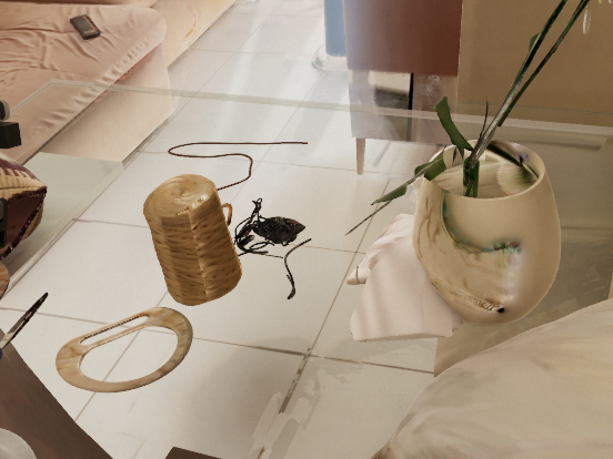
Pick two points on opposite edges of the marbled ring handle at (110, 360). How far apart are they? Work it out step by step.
Physical size ~ 16.1 cm
Edges: (63, 380), (191, 328)
Apparent size = sqrt((191 - 63)**2 + (380 - 328)**2) = 138 px
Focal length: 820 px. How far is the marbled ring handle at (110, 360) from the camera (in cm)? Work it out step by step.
Distance = focal length * physical size / apparent size = 820 * 16.1 / 138 = 95.7 cm
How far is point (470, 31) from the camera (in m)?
1.534
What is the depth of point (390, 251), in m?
1.015
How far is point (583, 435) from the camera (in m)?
0.719
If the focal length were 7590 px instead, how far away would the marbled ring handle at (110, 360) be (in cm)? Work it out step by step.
Distance = focal length * physical size / apparent size = 7590 * 16.1 / 138 = 885.5 cm
